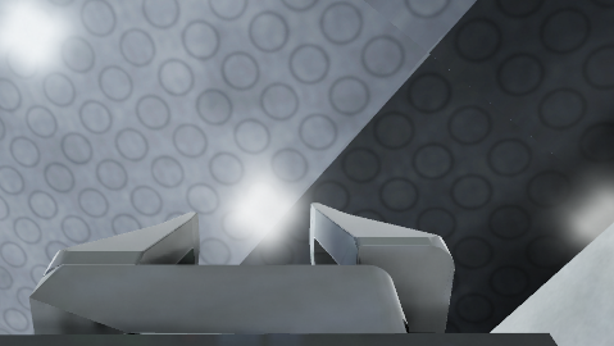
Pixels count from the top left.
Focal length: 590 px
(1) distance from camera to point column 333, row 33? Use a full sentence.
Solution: The camera sees point column 333, row 33 at a depth of 385 mm.
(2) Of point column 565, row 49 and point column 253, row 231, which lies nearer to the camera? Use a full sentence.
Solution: Comparing how far point column 565, row 49 and point column 253, row 231 are from the camera, the nearer is point column 565, row 49.
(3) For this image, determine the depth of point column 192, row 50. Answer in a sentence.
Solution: The camera's distance to point column 192, row 50 comes out to 405 mm.
